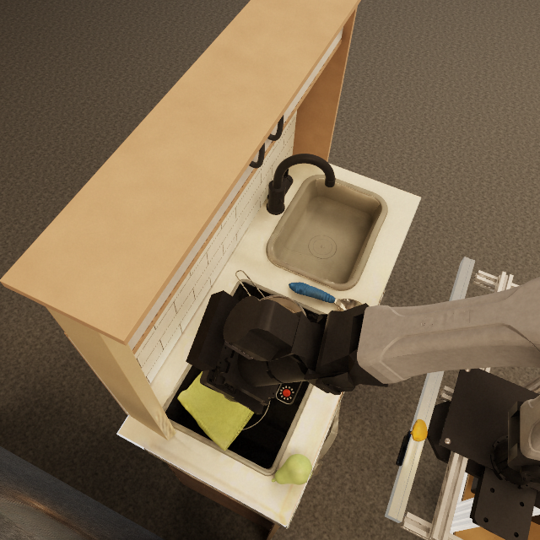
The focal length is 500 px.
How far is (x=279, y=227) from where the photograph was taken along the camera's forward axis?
0.922 metres

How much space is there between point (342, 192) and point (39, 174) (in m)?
1.342

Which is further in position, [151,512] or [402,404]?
[402,404]

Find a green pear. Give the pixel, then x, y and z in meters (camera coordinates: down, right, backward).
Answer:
(301,466), at (0.265, 0.043, -0.672)

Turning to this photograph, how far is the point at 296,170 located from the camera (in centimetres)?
100.4

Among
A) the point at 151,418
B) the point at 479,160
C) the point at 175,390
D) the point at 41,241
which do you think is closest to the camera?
the point at 41,241

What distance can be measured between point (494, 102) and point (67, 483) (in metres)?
2.167

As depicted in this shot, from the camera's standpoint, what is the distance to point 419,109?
6.968 ft

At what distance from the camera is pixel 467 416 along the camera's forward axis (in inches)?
28.36

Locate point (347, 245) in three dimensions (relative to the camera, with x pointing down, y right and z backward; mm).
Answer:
(-50, 154, -992)

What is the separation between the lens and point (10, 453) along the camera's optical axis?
1.306m

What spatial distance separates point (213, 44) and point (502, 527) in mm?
694

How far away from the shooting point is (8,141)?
194.0 centimetres

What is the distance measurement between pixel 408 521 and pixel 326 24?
2.094ft

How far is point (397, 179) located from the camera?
6.269 feet

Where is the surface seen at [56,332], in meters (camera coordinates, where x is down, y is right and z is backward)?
(0.194, -0.659, -1.530)

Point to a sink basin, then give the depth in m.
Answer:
(335, 249), 0.986 m

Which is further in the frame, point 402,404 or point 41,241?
point 402,404

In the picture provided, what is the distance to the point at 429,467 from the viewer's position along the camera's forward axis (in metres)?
1.363
